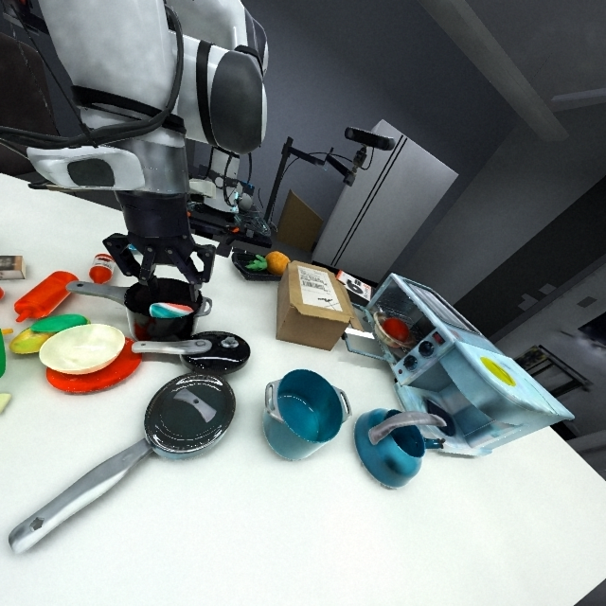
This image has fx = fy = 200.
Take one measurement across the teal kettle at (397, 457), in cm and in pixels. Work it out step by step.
True size: about 12.8 cm
Edge pixels: (395, 487), (401, 412)
Apparent size = sqrt((401 - 395)^2 + (487 - 412)^2) = 75 px
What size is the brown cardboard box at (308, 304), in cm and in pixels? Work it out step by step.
True size: about 23.6 cm
Edge pixels: (277, 298), (356, 315)
Apparent size = sqrt((356 - 277)^2 + (315 - 298)^2) = 81 px
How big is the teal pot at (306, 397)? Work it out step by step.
True size: about 13.6 cm
Edge pixels: (265, 436), (335, 386)
Apparent size = sqrt((335 - 265)^2 + (436 - 386)^2) = 86 px
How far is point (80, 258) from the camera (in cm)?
43.8
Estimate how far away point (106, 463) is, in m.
0.21
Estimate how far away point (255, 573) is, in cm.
21.2
